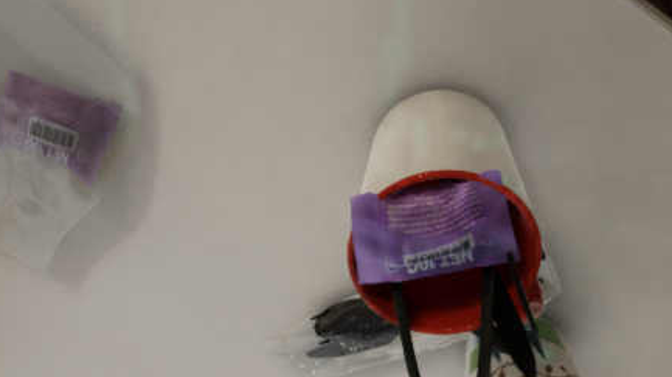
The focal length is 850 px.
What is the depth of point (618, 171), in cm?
48.0
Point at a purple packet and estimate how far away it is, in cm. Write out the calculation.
Pixel: (443, 244)
Edges: (352, 241), (510, 219)
Span in pixels = √((510 - 352)² + (241 - 219)²) = 160 px
Physical span ≈ 7.0 cm
Distance from the camera = focal length · physical span / span in pixels = 850 · 7.0 / 160 = 37.2 cm
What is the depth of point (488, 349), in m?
0.372
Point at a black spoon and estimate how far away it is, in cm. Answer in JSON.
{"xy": [517, 335], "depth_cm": 38.3}
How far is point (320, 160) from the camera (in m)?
0.483
